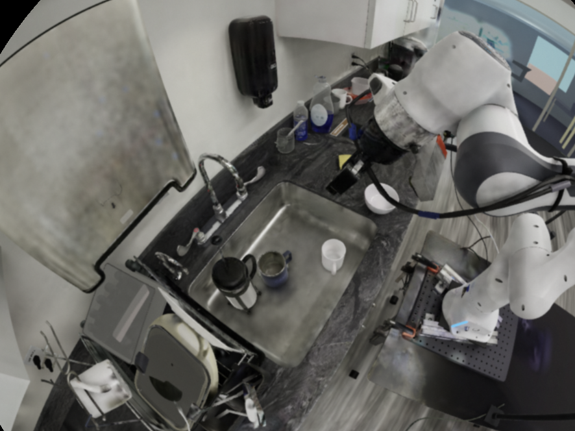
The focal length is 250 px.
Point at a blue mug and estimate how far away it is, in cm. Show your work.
Location: (274, 261)
Opposite edges: (274, 251), (274, 287)
Apparent size = 287 - 251 = 36 px
True size ≈ 12.4 cm
Distance from the camera = focal length * true size / apparent size = 250 * 12.4 / 36 = 86.1 cm
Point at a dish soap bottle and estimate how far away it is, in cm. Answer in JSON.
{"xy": [319, 102], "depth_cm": 90.4}
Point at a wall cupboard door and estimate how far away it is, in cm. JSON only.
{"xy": [394, 13], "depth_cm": 53.7}
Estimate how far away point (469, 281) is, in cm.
75.6
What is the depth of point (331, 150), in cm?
97.1
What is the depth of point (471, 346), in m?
0.63
